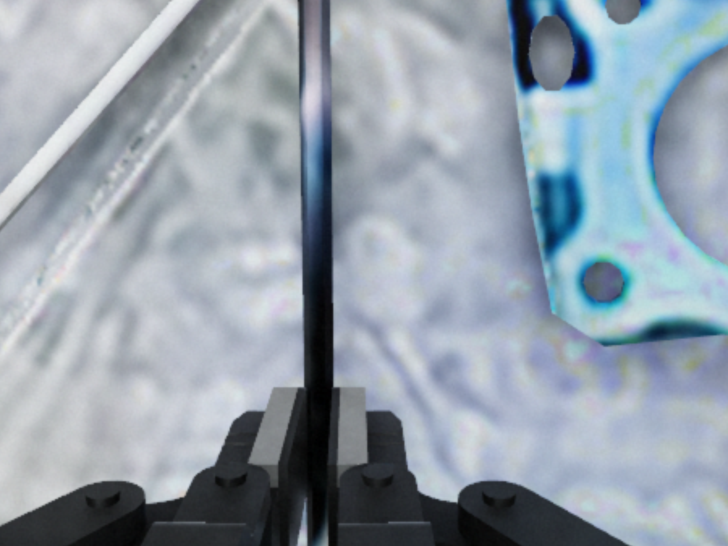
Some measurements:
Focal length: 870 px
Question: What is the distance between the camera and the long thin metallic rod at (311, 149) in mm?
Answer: Roughly 162 mm from the viewpoint.

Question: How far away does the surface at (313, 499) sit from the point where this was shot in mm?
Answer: 181 mm, roughly.

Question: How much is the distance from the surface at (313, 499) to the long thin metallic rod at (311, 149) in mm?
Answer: It comes to 72 mm.

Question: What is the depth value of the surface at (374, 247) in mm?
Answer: About 200 mm.

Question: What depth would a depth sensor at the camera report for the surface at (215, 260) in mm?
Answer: 209 mm or so.

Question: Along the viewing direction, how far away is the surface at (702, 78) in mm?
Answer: Somewhere near 176 mm.

